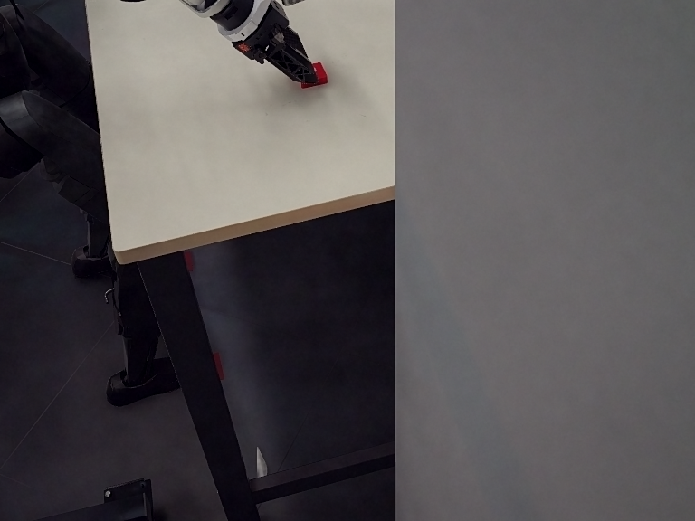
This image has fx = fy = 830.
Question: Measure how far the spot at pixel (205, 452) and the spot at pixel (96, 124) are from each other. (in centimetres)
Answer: Around 62.9 cm.

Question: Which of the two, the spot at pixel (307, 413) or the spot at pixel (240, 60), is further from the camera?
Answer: The spot at pixel (307, 413).

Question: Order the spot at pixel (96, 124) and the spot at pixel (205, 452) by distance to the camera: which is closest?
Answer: The spot at pixel (205, 452).

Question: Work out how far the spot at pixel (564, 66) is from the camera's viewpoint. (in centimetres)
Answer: Around 38.2 cm.

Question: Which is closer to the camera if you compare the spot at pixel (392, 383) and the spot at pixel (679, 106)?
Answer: The spot at pixel (679, 106).

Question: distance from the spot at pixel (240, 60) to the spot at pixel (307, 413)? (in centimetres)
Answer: Around 77.2 cm.

